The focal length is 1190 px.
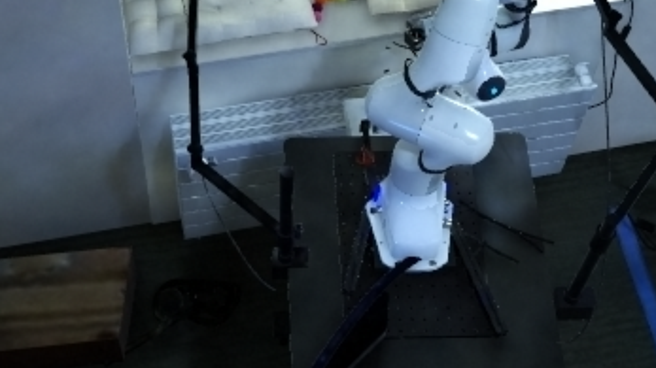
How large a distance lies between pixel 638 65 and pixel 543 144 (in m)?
0.793

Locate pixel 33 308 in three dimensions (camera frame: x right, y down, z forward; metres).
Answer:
(-0.763, 0.323, 3.067)

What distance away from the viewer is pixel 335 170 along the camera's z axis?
263.5cm

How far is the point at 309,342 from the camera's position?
7.964 feet

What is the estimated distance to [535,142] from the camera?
10.598ft

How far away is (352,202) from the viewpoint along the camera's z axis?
2.595m

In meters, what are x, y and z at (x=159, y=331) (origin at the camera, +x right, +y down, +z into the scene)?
(-0.454, 0.397, 3.208)

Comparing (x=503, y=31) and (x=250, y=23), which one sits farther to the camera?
(x=250, y=23)

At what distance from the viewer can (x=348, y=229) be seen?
2.560 metres

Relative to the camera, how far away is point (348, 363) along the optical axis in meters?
2.357

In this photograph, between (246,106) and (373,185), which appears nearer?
(373,185)

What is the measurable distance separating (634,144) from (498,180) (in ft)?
3.697

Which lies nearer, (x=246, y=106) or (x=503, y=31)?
(x=503, y=31)

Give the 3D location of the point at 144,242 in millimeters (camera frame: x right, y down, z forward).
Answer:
(-521, 166, 3366)

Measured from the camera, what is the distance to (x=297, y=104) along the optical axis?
2.980 meters

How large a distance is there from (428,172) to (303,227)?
1.194ft

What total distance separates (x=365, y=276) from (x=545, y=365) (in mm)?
405

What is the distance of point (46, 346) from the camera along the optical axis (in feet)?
9.905

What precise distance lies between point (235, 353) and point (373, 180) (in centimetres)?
85.1

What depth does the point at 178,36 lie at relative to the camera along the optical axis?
2751 mm

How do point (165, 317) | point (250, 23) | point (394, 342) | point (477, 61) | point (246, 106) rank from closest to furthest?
point (477, 61) < point (394, 342) < point (250, 23) < point (246, 106) < point (165, 317)

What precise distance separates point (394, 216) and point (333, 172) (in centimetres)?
24.3

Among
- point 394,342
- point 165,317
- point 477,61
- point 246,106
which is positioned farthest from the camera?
point 165,317
